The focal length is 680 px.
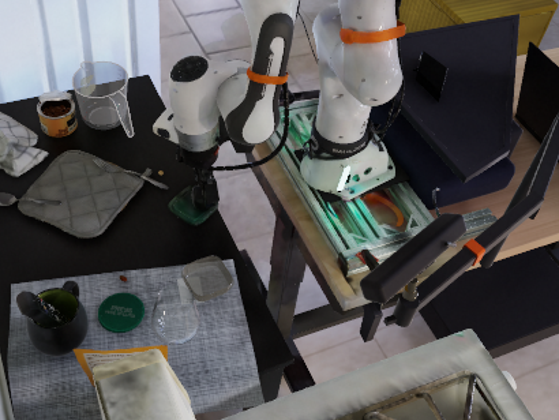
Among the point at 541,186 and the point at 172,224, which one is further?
the point at 172,224

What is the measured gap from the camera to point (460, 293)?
6.893 ft

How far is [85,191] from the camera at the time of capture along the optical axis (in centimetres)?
147.8

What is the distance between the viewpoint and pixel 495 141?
1.557 metres

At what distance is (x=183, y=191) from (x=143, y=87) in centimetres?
38.4

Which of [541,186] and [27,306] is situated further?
[27,306]

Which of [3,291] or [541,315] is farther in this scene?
[541,315]

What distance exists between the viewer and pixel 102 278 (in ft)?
4.455

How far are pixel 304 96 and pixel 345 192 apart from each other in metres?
0.374

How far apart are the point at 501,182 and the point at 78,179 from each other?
38.29 inches

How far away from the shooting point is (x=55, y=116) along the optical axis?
5.231 feet

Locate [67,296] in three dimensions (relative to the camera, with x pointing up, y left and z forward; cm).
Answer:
(-15.8, 38.6, 123.2)

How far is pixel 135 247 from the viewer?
4.658 feet

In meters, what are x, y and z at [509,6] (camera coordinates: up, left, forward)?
(0.852, -0.960, 2.843)

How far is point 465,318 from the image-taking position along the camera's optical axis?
204.4 centimetres

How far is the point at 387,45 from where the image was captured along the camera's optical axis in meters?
1.239

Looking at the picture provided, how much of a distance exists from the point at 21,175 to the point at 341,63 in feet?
2.506
